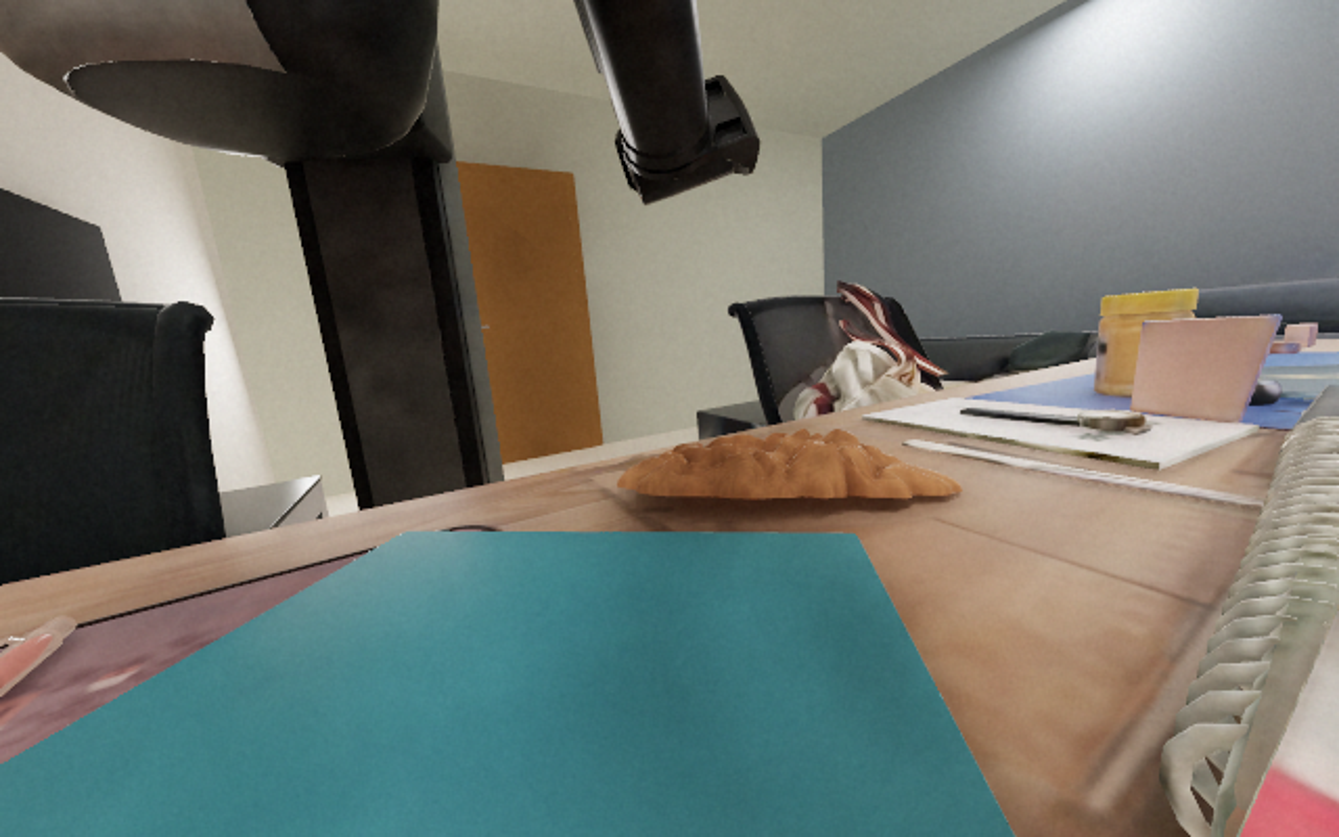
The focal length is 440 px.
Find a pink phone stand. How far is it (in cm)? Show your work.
Location: (1197, 352)
Endpoints: (1217, 421), (1230, 318)
Size in pixels = sqrt((1230 - 1217)^2 + (421 - 318)^2) = 104 px
Real size: about 7.4 cm
Distance = focal length * real size / size in pixels = 440 * 7.4 / 104 = 31.3 cm
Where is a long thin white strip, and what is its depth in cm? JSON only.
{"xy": [1212, 496], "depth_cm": 20.5}
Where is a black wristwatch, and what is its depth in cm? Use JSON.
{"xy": [1120, 421], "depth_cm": 29.9}
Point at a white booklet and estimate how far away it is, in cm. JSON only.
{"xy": [1193, 436], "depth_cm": 28.8}
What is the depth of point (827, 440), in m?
0.26
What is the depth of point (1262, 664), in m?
0.07
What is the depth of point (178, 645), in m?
0.16
